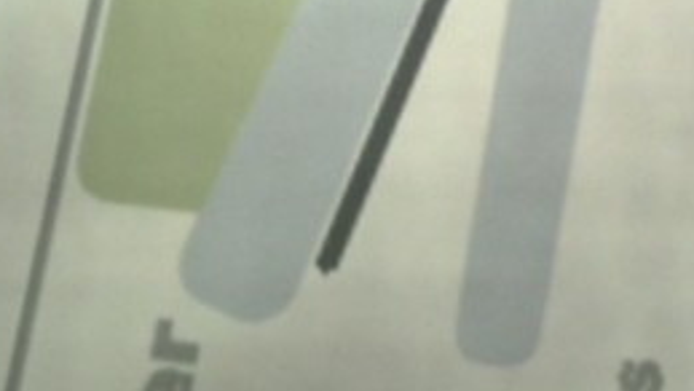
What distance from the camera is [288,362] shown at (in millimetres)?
72

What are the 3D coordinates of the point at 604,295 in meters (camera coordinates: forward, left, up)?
(0.069, -0.014, -0.005)

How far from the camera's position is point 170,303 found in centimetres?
7.4

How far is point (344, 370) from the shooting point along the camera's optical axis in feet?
0.23

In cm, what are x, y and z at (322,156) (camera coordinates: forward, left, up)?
(7.4, 0.1, 0.2)

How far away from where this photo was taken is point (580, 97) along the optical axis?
0.07m

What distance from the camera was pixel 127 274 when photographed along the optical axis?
75 mm

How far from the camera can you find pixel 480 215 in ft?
0.23

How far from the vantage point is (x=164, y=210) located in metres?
0.07

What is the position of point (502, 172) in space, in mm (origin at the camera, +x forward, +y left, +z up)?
(71, -8, 1)

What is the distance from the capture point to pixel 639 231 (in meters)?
0.07

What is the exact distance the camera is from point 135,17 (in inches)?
3.06
